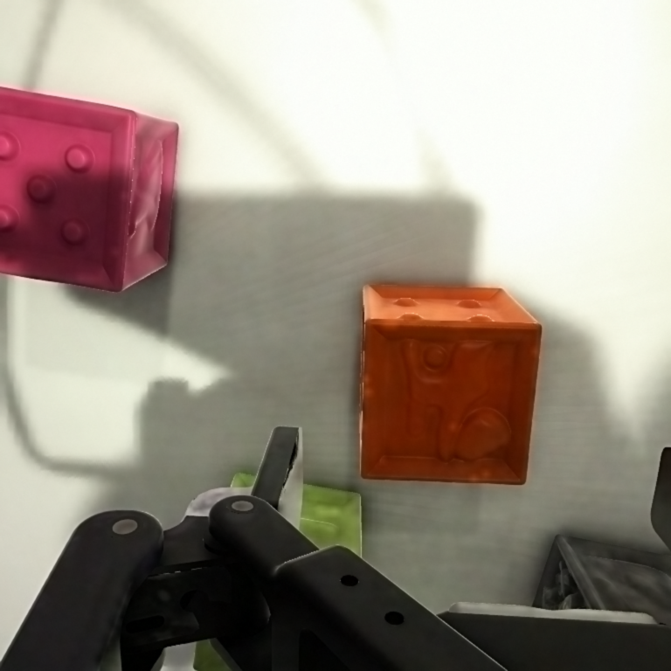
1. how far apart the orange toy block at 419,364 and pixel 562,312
78mm
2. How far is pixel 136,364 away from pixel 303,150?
107mm
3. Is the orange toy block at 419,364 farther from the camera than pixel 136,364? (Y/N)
N
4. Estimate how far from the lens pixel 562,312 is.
247mm
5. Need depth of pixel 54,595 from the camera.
89mm
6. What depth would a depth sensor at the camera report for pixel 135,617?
105mm
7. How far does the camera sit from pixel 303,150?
234mm
